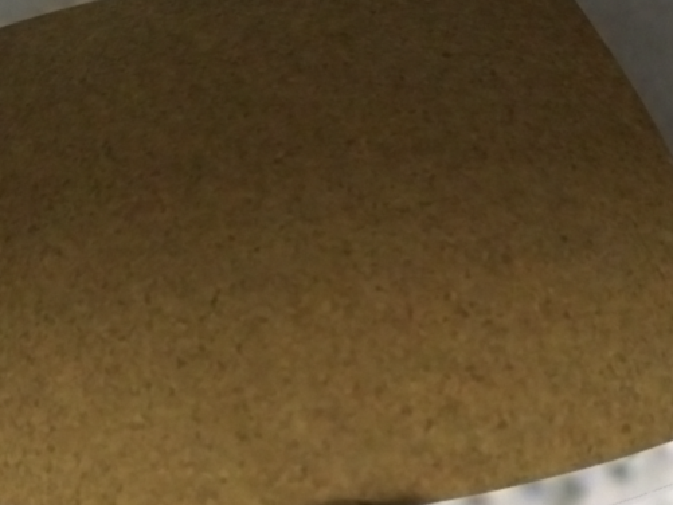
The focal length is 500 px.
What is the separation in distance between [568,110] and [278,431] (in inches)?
7.37

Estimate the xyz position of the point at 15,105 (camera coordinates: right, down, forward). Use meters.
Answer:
(-0.176, -0.079, 0.223)

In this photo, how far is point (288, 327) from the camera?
0.530ft

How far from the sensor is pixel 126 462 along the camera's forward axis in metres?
0.140

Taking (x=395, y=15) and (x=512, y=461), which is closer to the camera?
(x=512, y=461)

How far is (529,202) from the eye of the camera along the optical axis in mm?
184

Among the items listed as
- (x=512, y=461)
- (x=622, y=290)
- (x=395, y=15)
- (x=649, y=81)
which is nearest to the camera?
(x=512, y=461)

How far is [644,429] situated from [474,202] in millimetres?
105

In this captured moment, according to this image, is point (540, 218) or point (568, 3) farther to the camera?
point (568, 3)

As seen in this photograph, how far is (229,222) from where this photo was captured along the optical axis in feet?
0.597

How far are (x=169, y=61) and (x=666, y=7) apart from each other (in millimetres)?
248

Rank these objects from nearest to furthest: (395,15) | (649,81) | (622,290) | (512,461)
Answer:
1. (512,461)
2. (622,290)
3. (649,81)
4. (395,15)

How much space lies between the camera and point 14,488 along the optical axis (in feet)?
0.436

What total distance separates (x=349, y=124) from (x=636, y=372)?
0.491ft

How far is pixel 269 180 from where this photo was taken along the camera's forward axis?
19.1 centimetres

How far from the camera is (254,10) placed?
0.250 metres

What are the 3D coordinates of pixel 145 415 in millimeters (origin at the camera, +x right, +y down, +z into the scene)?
(-62, 53, 147)

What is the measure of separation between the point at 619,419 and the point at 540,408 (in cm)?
3.0

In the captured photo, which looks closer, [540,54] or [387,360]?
[387,360]

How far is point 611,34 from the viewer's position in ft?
0.754

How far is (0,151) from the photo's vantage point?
0.680 feet

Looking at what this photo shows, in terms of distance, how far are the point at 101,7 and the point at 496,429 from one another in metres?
0.315

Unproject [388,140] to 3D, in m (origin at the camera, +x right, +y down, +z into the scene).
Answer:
(0.021, -0.046, 0.200)
